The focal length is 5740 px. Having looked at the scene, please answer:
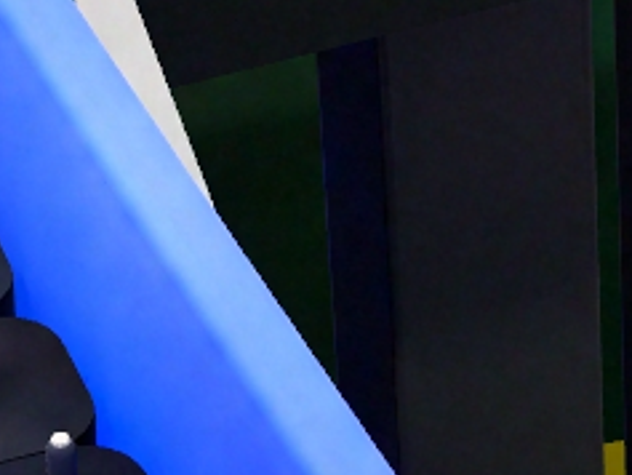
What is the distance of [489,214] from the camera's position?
3.418 ft

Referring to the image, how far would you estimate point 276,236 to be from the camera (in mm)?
2015

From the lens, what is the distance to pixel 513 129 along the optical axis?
103.2 centimetres

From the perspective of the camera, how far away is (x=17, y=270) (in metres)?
0.646

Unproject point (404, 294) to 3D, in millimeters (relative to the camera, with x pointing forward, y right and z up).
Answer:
(1047, 16, -10)

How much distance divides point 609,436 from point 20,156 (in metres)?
1.298

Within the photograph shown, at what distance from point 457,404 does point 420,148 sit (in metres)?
0.062

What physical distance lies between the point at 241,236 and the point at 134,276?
1.414 m

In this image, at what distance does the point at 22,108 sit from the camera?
626 millimetres

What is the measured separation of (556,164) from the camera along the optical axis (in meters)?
1.040

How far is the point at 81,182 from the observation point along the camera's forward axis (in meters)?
0.612

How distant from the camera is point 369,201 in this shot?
104.5 centimetres

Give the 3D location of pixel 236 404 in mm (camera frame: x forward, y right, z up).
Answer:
(580, -8, -17)

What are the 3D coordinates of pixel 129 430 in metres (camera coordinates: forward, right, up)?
(0.620, -0.020, -0.021)

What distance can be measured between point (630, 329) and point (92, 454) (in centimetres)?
65.6

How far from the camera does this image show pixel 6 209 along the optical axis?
2.112 ft
